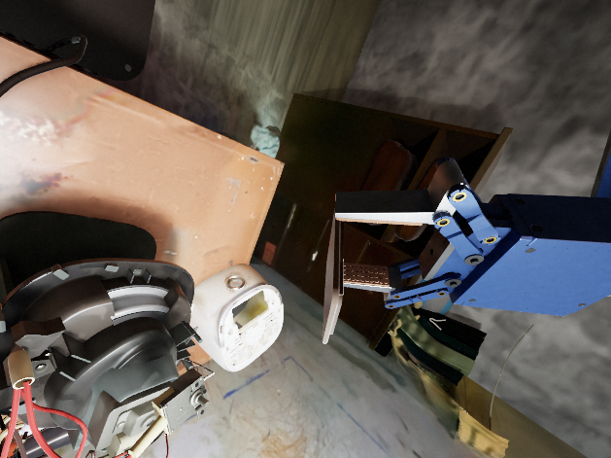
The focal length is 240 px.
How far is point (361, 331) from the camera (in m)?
1.20
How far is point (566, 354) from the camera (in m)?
1.12
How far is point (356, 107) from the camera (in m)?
1.16
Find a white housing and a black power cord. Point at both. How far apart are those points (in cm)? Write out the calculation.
White housing: pixel (216, 296), depth ≈ 54.4 cm
Black power cord: pixel (15, 78), depth ≈ 23.7 cm
Difference across the image ≈ 28.5 cm
Depth difference = 54.4 − 23.7 = 30.7 cm
Total distance = √(difference across the image² + depth difference²) = √(28.5² + 30.7²) = 41.9 cm
